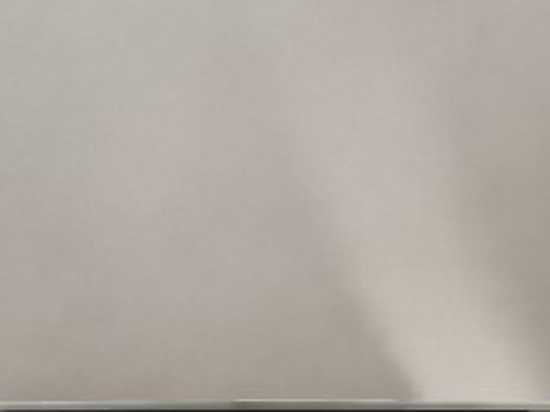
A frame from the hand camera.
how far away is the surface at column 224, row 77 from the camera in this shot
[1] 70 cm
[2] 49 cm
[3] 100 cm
2
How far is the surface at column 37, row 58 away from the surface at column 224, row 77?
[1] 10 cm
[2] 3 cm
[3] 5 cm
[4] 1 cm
1
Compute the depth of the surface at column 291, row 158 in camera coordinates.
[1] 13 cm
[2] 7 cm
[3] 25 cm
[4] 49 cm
4
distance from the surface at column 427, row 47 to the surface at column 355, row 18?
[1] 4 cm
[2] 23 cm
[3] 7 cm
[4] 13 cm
1
